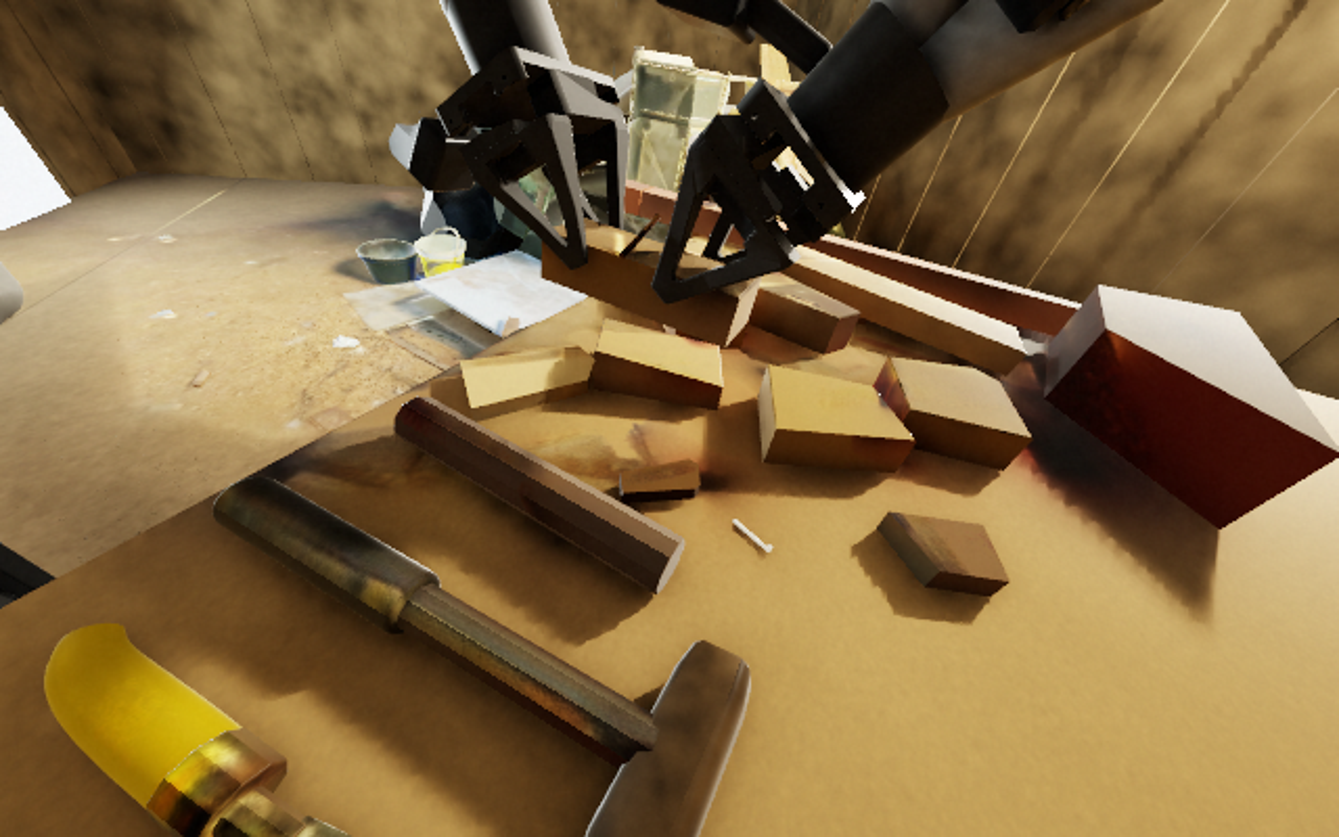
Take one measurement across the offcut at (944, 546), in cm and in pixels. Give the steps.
Real size ≈ 5.0 cm
Edges: (938, 589), (948, 519)
Size in pixels = sqrt((948 - 938)^2 + (589 - 519)^2) = 71 px
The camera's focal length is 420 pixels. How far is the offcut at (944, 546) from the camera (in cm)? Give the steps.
Depth = focal length * real size / size in pixels = 420 * 5.0 / 71 = 29.6 cm
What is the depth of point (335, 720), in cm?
19.0
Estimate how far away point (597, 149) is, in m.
0.283
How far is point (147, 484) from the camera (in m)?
1.116
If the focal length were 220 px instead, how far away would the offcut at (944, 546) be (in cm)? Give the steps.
Depth = focal length * real size / size in pixels = 220 * 5.0 / 71 = 15.5 cm
